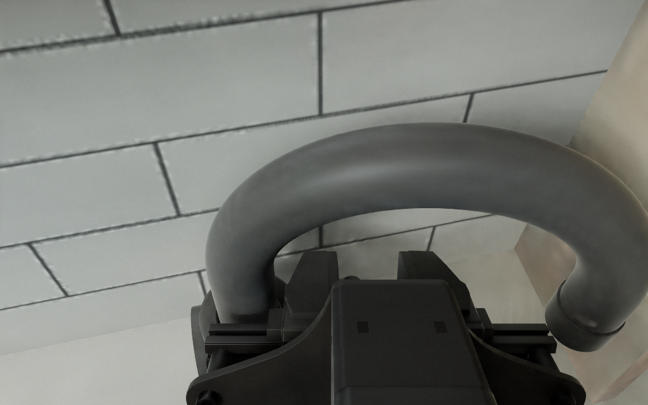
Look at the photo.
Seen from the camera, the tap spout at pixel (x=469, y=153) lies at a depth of 0.126 m.
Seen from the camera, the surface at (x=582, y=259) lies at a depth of 0.151 m.
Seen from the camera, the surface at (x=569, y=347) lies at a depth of 0.186 m.
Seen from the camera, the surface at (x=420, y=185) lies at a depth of 0.127 m.
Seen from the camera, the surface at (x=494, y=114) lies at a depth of 0.195 m.
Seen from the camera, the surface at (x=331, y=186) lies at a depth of 0.132 m.
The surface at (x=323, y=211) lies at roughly 0.136 m from the camera.
